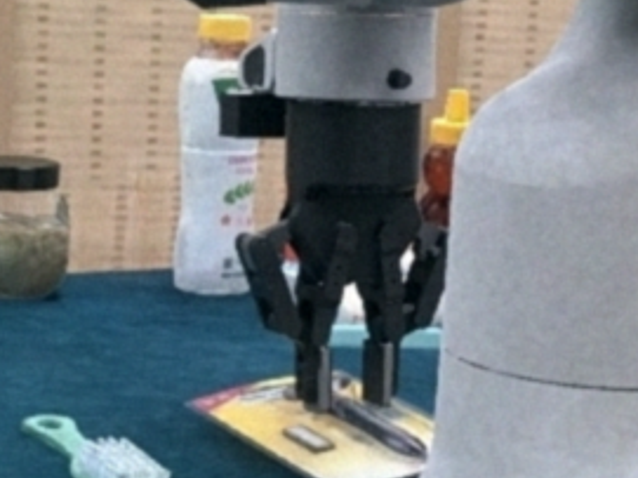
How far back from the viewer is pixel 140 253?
2.151m

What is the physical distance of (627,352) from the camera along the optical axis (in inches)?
24.92

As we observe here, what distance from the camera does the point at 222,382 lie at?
1.218 m

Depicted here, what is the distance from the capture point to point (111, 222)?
7.004 feet

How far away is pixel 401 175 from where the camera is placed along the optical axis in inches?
40.27

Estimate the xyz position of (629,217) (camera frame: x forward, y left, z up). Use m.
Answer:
(0.625, -0.103, 0.007)

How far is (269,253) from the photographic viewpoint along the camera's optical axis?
3.337ft

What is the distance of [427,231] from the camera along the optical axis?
1.072 meters

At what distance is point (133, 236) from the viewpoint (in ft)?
7.037

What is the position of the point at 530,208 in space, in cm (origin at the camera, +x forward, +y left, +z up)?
(63.5, -7.1, 1.0)
